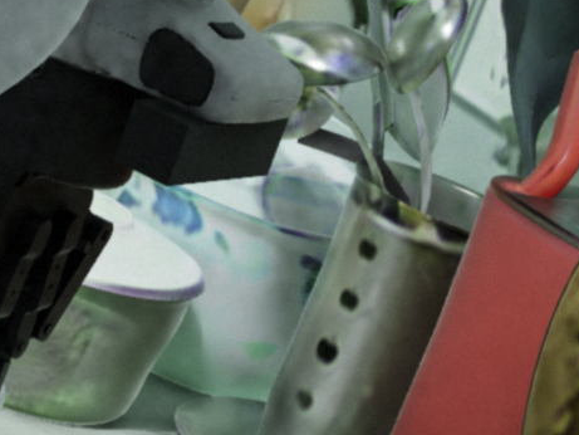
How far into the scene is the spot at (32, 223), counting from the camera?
3.8 feet
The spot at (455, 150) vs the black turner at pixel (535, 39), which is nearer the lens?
the black turner at pixel (535, 39)
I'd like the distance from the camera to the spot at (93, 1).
3.7 feet
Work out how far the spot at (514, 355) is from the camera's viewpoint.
4.5 feet
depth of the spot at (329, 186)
5.3 feet
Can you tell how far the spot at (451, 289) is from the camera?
4.7 feet
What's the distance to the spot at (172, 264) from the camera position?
5.1 feet
